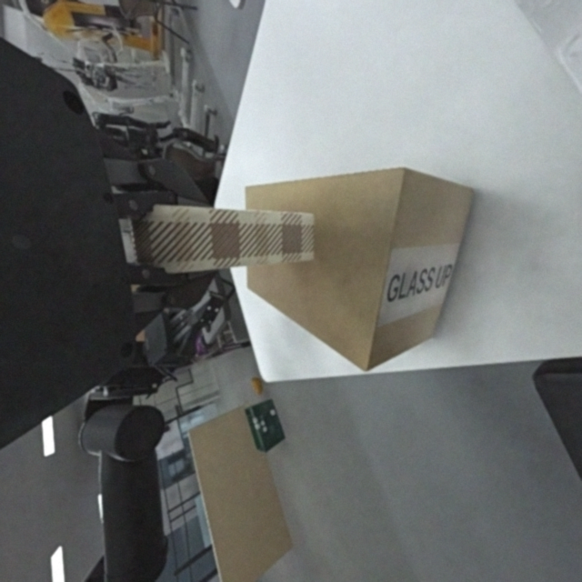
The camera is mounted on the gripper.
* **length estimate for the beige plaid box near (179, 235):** 10.1 cm
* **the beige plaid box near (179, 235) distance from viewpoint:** 10.9 cm
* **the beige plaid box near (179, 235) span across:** 3.2 cm
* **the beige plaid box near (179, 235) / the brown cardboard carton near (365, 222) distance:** 11.3 cm
